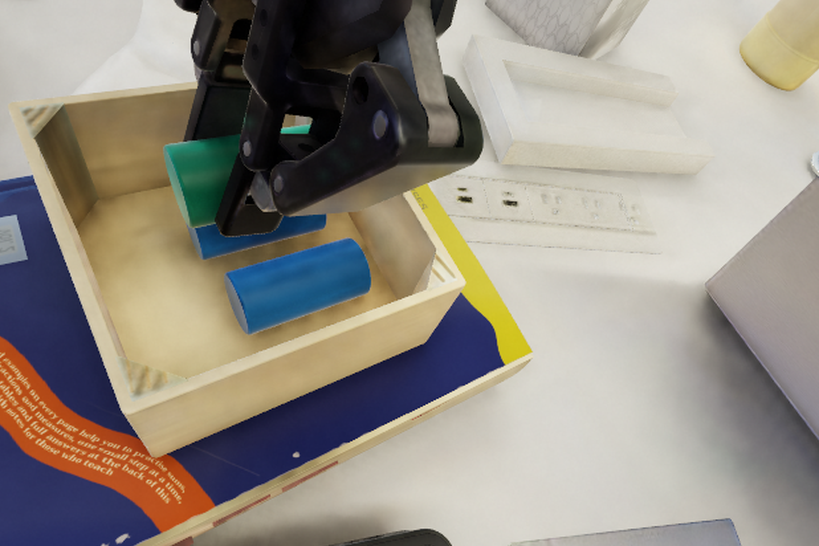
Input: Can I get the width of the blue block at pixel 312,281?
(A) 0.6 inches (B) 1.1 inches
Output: B
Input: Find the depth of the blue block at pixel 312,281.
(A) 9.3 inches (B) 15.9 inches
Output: A
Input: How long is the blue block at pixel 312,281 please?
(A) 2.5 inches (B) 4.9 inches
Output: A
